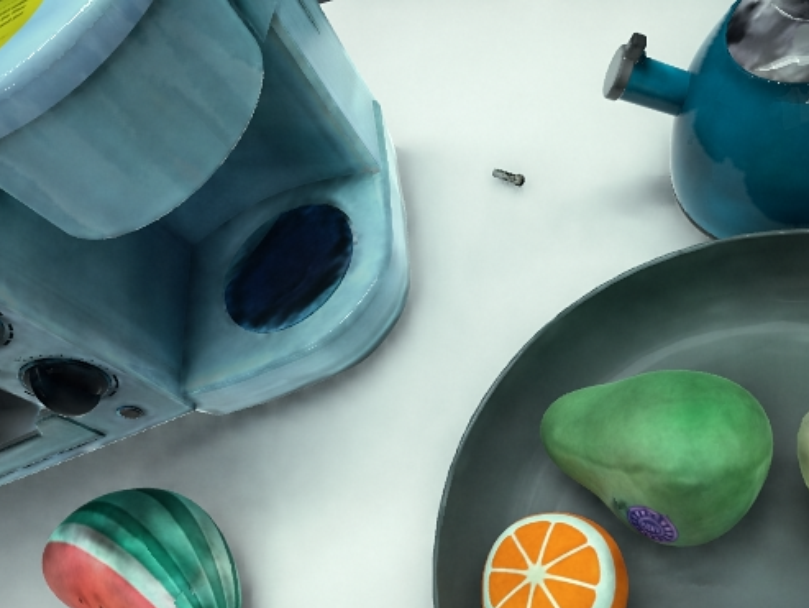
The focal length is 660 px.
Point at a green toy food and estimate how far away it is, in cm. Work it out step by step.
Position in the image: (650, 447)
Opposite edges: (600, 384), (747, 510)
Apparent size = √((747 - 600)² + (510 - 384)²) = 194 px
Physical size ≈ 6.7 cm
Distance from the camera = focal length · physical size / apparent size = 660 · 6.7 / 194 = 22.8 cm
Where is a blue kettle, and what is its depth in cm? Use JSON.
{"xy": [734, 178], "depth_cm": 27.5}
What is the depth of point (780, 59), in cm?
24.8
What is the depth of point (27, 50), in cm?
19.1
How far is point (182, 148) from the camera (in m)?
0.23
